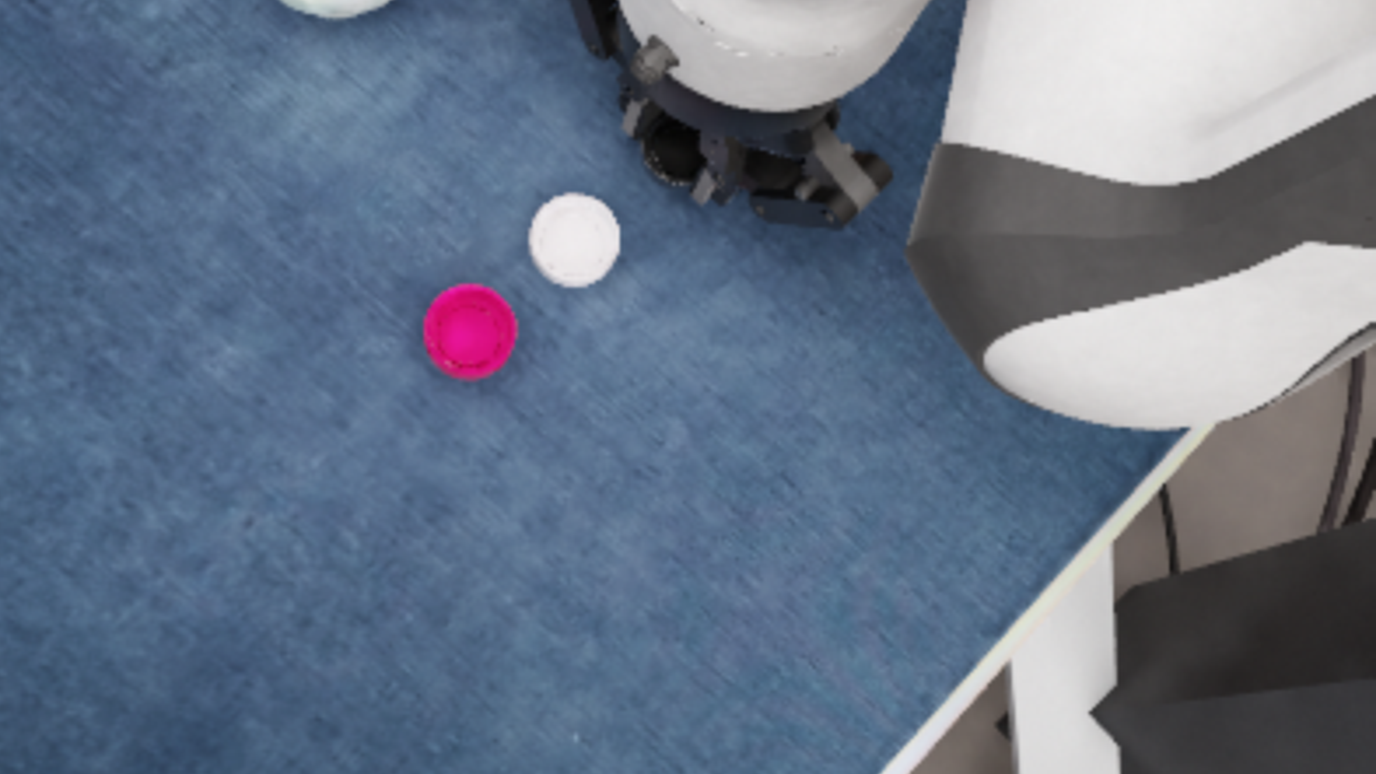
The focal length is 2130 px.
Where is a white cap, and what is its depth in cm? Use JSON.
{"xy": [565, 257], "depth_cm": 78.0}
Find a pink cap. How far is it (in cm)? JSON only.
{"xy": [460, 344], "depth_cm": 77.0}
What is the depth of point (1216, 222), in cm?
41.6
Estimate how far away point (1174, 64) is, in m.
0.451
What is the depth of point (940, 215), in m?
0.475
